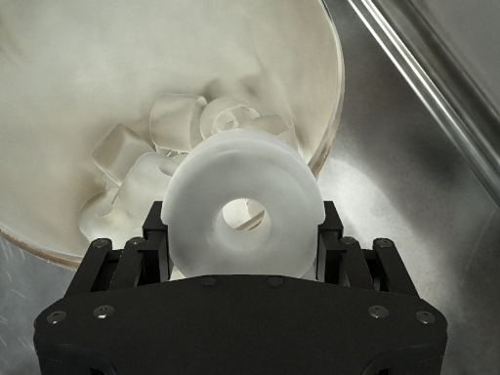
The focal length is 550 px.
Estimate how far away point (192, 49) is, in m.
0.45
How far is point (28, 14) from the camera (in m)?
0.35
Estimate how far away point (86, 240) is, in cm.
47.5
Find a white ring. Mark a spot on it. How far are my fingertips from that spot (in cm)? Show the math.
Where the fingertips would meet: at (244, 229), depth ≈ 18.3 cm
White ring: at (193, 251), depth ≈ 16.6 cm
Forward = object depth - fingertip depth = 16.6 - 18.3 = -1.7 cm
Right of the fingertips ≈ -1.5 cm
Down from the fingertips ≈ 0.5 cm
Distance = √(forward² + right² + down²) = √((-1.7)² + (-1.5)² + 0.5²) = 2.3 cm
